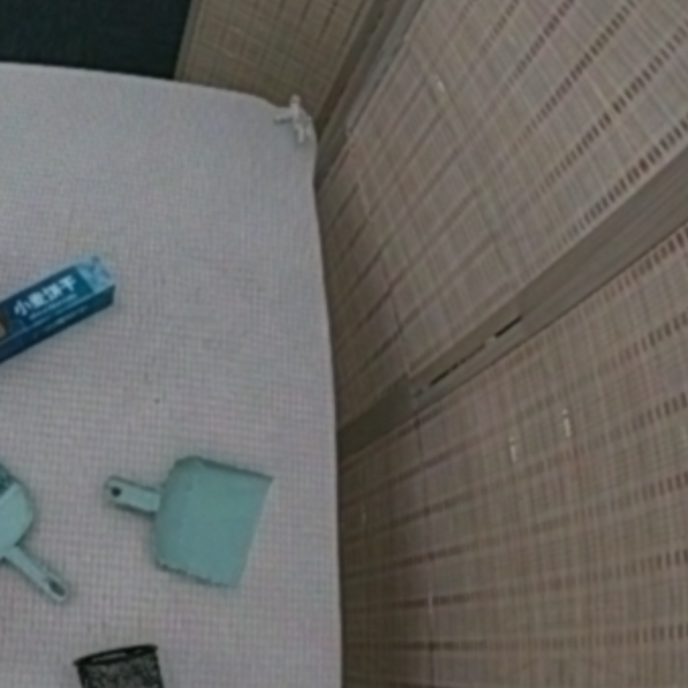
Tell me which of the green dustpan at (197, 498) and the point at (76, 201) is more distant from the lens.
The point at (76, 201).
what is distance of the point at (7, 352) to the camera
63.5 cm.
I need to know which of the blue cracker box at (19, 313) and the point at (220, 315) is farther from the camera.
The point at (220, 315).
